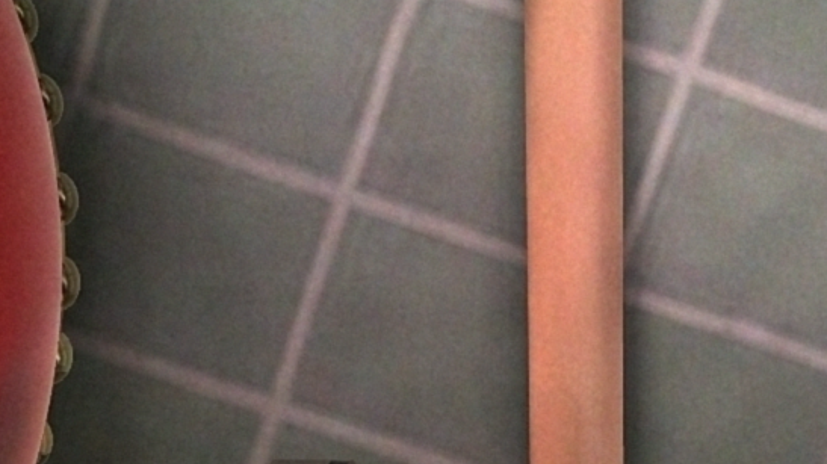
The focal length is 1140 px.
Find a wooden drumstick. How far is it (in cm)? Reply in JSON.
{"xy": [558, 94], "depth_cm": 17.2}
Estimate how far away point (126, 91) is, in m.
0.186
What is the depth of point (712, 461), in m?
0.194
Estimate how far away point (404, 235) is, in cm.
18.9
